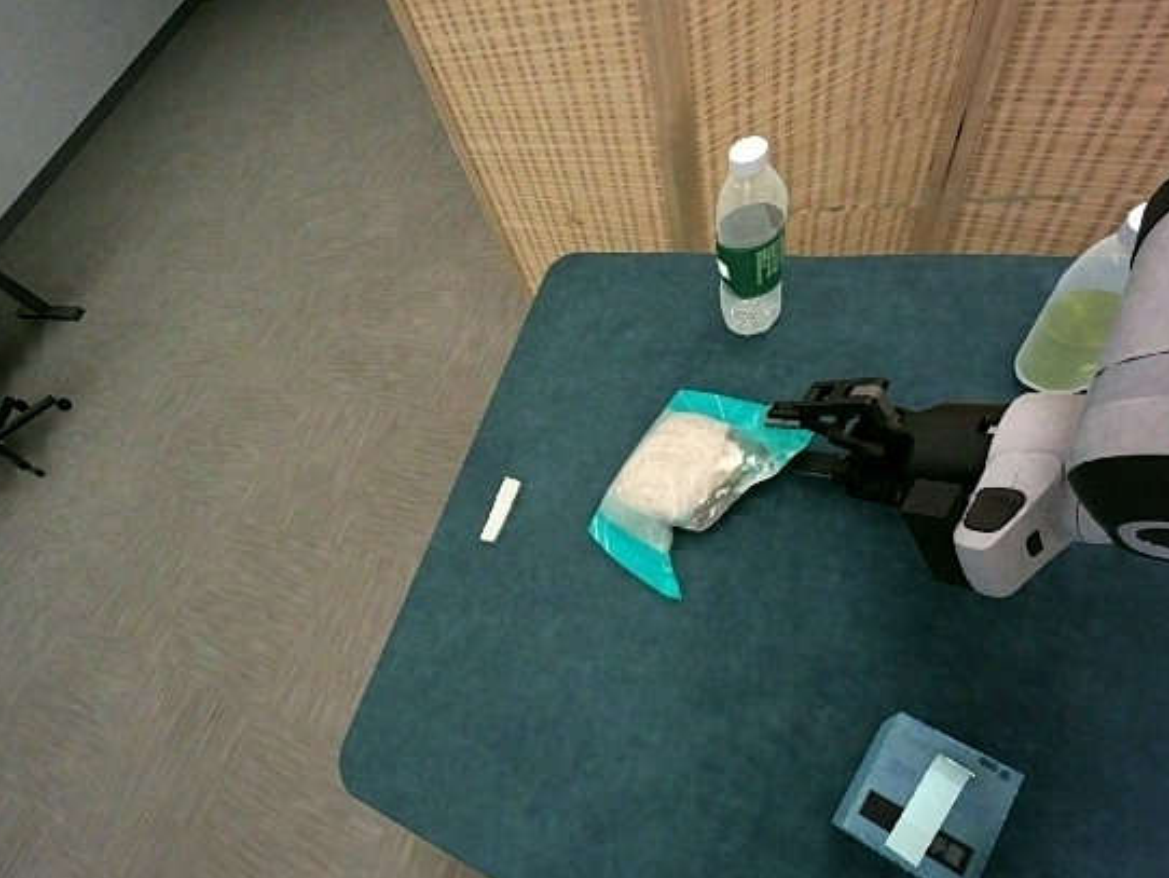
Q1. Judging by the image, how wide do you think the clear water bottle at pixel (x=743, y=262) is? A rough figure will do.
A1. 6 centimeters

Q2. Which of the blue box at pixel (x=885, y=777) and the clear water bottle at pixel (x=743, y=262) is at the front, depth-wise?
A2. The blue box

